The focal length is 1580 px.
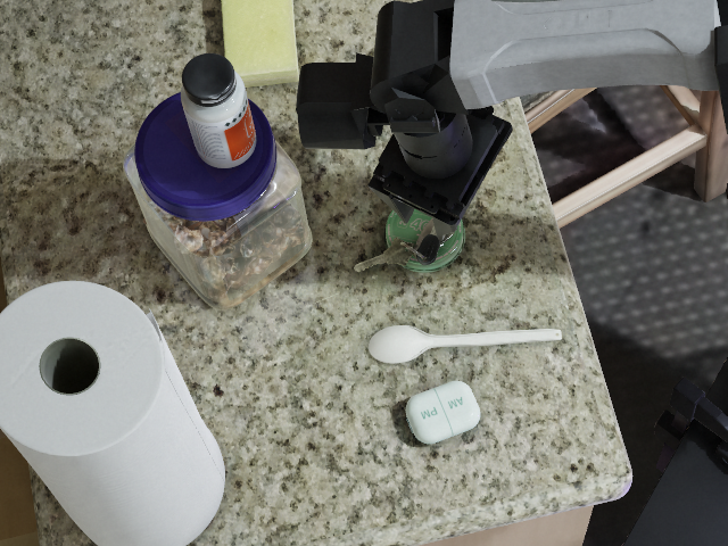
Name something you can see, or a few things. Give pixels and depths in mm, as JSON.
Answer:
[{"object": "white paper towel roll", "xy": [120, 420], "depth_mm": 1085}, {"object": "small white case", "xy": [439, 413], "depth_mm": 1347}, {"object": "keys", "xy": [427, 248], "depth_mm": 1407}, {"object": "white spoon", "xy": [386, 348], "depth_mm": 1386}, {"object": "white bottle", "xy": [218, 146], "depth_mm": 1248}]

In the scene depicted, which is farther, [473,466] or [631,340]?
[631,340]

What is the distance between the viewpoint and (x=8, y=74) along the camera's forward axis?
1537mm

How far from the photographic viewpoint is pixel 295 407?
4.526 feet

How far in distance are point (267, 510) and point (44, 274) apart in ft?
1.008

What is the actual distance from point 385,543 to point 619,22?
503 millimetres

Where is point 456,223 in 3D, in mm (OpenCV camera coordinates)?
(75, -40, 1277)

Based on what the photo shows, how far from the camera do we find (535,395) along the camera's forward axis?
1372mm

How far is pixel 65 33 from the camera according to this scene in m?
1.553

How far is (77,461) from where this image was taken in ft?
3.564

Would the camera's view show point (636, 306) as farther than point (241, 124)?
Yes

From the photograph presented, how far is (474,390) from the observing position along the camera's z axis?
137.7 centimetres

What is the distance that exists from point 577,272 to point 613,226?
0.099 m

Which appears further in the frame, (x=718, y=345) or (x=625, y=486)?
(x=718, y=345)

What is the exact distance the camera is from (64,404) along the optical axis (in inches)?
42.98

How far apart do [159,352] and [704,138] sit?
1365 millimetres

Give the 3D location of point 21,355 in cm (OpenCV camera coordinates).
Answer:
(-24.0, 5.8, 110.8)

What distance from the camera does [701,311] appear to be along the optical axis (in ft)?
7.993
